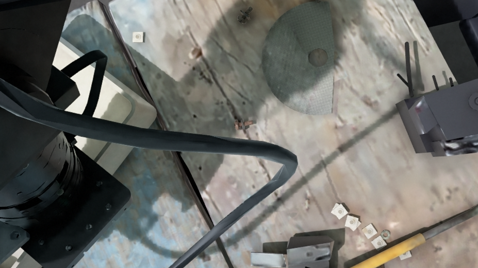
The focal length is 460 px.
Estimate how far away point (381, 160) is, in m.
0.390
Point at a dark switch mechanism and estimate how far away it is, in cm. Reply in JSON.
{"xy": [459, 116], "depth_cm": 32.5}
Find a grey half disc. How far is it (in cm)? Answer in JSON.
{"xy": [289, 55], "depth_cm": 40.0}
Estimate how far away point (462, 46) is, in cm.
106.2
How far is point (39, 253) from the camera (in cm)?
27.4
